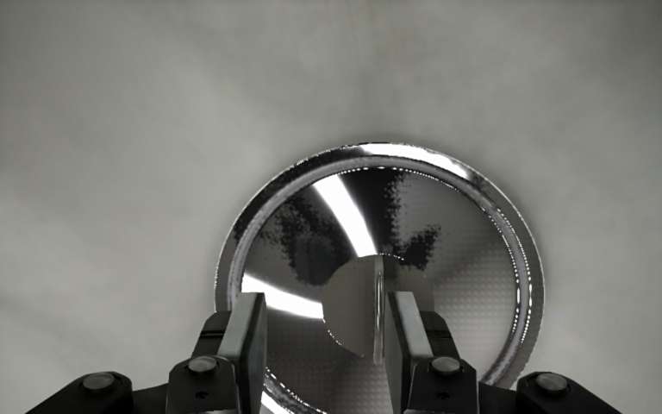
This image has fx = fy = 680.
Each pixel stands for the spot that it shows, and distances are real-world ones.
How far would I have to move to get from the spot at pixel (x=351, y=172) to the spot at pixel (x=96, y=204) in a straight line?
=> It's about 7.7 cm.
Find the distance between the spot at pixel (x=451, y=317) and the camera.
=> Roughly 20.5 cm.
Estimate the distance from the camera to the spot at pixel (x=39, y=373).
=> About 22.0 cm.
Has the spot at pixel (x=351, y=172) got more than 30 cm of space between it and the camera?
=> No
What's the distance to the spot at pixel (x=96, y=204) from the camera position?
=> Its depth is about 20.4 cm.
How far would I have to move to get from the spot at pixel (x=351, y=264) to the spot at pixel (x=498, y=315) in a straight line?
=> Around 4.8 cm, point to point.
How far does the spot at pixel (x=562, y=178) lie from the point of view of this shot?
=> 19.6 cm, roughly.
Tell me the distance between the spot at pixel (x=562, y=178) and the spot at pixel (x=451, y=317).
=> Around 5.2 cm, point to point.
